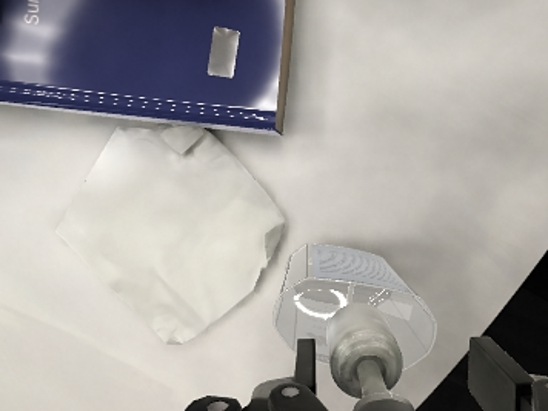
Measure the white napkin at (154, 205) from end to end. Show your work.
Real size ≈ 13.4 cm
Opposite edges: (101, 152), (246, 296)
Size in pixels = √((246 − 101)² + (296 − 152)²) = 204 px
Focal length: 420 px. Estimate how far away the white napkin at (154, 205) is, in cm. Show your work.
Depth = focal length × real size ÷ size in pixels = 420 × 13.4 ÷ 204 = 27.6 cm
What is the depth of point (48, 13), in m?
0.223
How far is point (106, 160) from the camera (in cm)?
27.5
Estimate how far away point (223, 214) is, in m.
0.280
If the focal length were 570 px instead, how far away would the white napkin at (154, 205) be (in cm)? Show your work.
Depth = focal length × real size ÷ size in pixels = 570 × 13.4 ÷ 204 = 37.4 cm
